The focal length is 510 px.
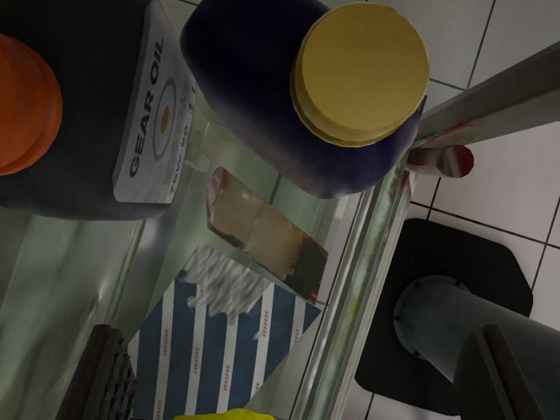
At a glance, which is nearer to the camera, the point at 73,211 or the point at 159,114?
the point at 73,211

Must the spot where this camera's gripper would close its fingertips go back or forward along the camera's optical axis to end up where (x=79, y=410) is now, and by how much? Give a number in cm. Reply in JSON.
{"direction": "back", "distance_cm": 2.5}

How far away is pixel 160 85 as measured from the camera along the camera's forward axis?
25.2 centimetres

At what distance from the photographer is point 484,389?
0.113 metres

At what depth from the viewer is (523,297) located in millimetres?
1248

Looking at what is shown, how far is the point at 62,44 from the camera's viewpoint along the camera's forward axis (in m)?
0.177

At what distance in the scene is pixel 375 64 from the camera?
0.529ft

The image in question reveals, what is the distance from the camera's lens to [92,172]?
19.9 cm

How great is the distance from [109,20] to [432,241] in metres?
1.147

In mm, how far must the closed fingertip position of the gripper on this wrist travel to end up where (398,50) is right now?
100

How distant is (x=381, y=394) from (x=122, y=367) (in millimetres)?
1225

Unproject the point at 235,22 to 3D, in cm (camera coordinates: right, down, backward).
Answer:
(-1.8, -7.5, -20.4)

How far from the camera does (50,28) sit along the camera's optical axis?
177 mm

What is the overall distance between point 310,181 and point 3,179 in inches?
5.91

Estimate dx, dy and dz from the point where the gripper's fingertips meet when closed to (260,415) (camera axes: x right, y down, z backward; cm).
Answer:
(-1.8, 10.9, -23.3)

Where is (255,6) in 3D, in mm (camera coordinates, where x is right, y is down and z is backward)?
(-10, -81, -203)

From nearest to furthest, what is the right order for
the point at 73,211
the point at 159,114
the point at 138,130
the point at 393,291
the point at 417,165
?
the point at 73,211 → the point at 138,130 → the point at 159,114 → the point at 417,165 → the point at 393,291

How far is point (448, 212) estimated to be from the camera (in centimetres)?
126.8

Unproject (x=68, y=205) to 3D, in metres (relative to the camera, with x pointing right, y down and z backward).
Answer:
(-0.083, -0.002, -0.200)

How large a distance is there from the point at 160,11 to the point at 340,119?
124 millimetres

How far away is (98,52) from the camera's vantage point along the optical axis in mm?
186

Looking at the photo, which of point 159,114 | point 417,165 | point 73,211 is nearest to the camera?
point 73,211

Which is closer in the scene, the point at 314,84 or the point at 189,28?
the point at 314,84

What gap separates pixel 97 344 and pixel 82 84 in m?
0.103

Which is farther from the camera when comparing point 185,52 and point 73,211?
point 185,52

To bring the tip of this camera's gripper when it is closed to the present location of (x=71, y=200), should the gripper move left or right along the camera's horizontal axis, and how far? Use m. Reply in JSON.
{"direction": "left", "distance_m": 0.086}

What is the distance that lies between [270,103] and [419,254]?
3.626 feet
